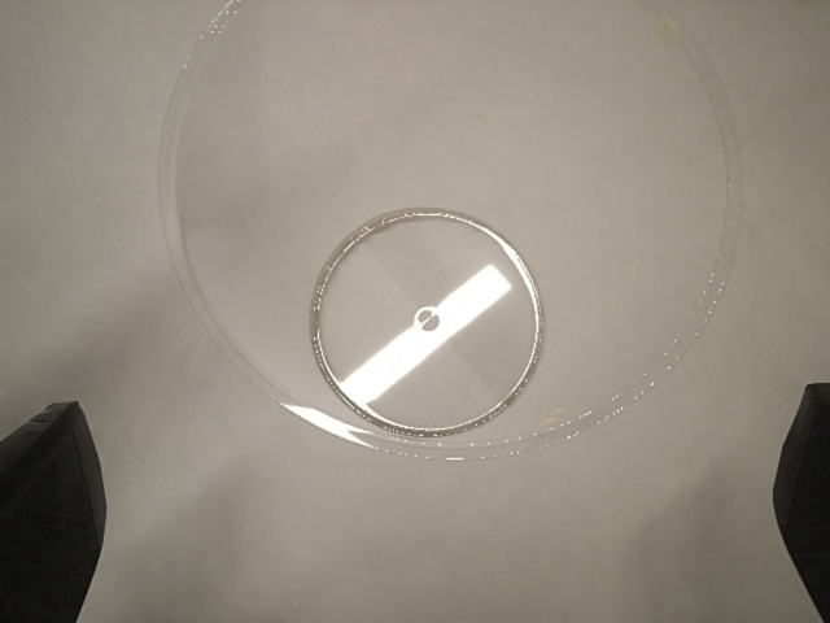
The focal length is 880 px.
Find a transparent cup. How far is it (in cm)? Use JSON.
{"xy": [470, 261], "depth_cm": 20.5}
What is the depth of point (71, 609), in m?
0.12
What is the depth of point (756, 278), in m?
0.21
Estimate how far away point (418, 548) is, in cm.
19.3
